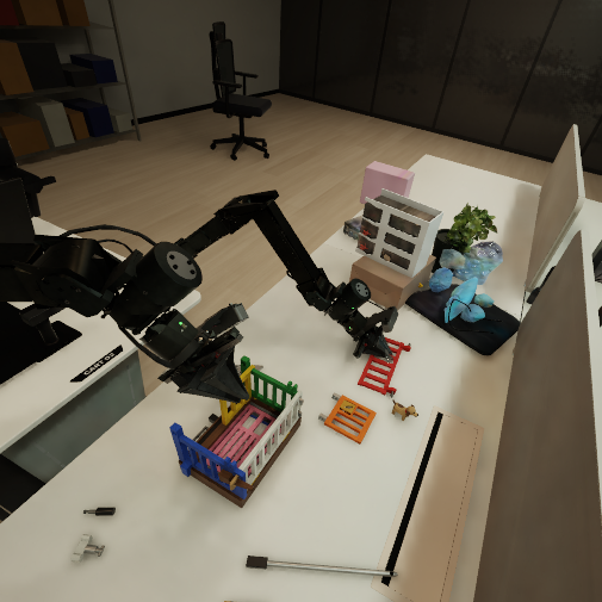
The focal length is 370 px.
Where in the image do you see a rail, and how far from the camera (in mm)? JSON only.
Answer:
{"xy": [250, 562], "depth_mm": 554}

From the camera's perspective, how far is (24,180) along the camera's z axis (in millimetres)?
1122

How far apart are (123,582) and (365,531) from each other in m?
0.377

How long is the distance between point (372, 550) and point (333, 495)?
0.359 ft

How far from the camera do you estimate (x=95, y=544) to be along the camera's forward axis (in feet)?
1.892

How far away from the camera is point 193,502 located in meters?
0.630

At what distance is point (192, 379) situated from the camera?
1.608 ft

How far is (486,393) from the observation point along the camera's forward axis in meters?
0.852

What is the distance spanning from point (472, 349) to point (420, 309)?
18.8cm

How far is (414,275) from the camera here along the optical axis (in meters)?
1.068

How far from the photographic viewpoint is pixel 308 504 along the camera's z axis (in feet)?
2.076

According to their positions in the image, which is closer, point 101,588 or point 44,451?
point 101,588

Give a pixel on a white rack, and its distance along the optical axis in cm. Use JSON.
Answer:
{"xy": [390, 233], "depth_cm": 104.2}

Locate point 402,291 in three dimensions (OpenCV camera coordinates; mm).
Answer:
(289, -25, 1025)

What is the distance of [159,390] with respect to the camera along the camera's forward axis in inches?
31.93

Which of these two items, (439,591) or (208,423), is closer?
(439,591)

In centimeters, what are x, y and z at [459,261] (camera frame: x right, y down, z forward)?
(49.4, -12.0, 111.4)

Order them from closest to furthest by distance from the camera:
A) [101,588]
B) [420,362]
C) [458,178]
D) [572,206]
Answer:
[101,588] → [420,362] → [572,206] → [458,178]

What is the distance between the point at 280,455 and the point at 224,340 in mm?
365
